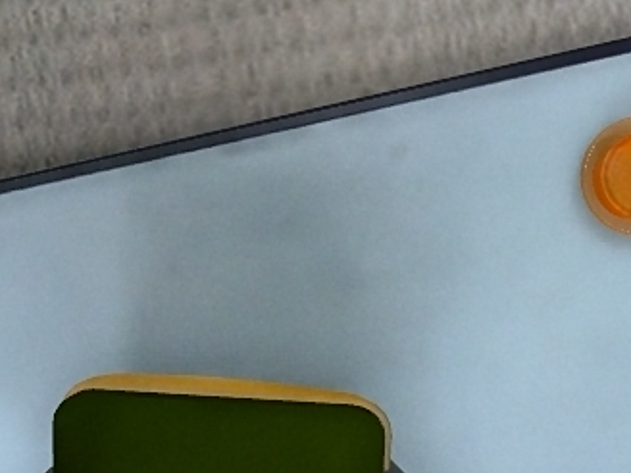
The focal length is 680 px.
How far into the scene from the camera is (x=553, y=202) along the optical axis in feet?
0.62

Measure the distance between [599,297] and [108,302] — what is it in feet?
0.42

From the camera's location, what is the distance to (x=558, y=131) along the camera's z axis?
0.622 feet

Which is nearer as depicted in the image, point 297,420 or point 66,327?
point 297,420

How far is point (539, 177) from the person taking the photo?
0.617 feet

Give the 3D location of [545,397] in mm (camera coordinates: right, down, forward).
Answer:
(59, 43, 184)

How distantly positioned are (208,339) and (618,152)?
0.11 m

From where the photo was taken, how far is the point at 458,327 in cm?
18.3

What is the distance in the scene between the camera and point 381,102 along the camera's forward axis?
0.18 meters

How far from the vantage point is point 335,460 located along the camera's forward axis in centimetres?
13.4

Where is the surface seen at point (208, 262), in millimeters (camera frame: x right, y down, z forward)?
(-28, 7, 178)

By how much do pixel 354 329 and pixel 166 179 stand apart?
63mm

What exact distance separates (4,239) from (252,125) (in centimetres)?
7.2

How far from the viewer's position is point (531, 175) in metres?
0.19

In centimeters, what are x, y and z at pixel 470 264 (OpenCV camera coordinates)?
(4.0, 0.8, 18.5)

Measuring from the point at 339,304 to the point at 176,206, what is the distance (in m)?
0.05

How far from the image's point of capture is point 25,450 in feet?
0.55

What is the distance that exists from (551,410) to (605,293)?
34 millimetres

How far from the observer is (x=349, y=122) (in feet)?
0.60

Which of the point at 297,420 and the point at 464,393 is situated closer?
the point at 297,420
